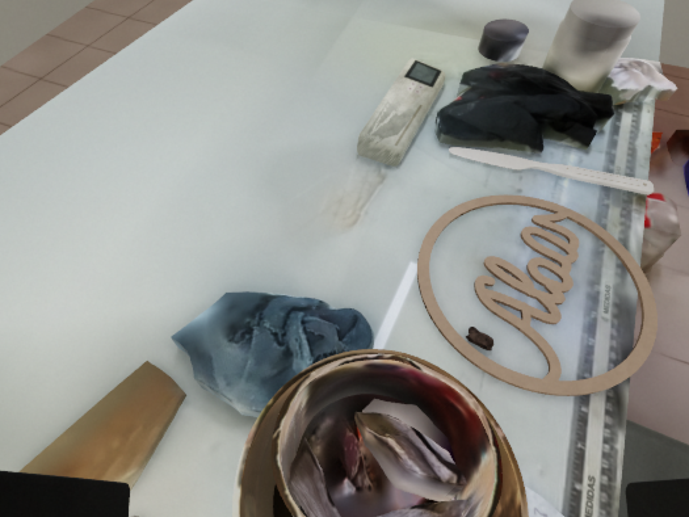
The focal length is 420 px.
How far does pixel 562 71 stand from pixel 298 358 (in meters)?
0.425

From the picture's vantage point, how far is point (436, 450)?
0.175m

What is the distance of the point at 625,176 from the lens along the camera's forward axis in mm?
409

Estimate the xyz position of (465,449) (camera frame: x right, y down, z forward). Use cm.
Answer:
(5.1, 8.2, 17.8)

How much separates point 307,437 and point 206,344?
0.110 metres

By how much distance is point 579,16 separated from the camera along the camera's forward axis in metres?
0.428

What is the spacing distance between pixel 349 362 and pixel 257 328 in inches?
4.51

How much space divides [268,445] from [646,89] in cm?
53.8

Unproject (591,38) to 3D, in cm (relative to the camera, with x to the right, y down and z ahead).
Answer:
(24.7, -21.9, 42.9)

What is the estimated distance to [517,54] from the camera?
528mm

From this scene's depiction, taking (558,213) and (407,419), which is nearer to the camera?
(407,419)

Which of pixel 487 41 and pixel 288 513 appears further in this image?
pixel 487 41

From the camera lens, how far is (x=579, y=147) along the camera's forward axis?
43.8 centimetres

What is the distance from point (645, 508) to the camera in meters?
0.071

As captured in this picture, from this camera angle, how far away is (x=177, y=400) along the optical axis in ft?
0.911

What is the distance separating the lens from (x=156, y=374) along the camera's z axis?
0.934 ft

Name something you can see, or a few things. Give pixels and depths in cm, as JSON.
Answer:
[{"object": "black cloth", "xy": [551, 113], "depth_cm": 42.7}, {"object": "brown wooden ring sign", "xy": [551, 357], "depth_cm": 30.3}, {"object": "remote control", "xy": [427, 82], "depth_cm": 47.2}, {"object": "crumpled white sheet", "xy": [635, 84], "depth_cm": 46.5}, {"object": "brown curved strip", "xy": [96, 449], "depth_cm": 24.9}]

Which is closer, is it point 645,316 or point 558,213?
point 645,316
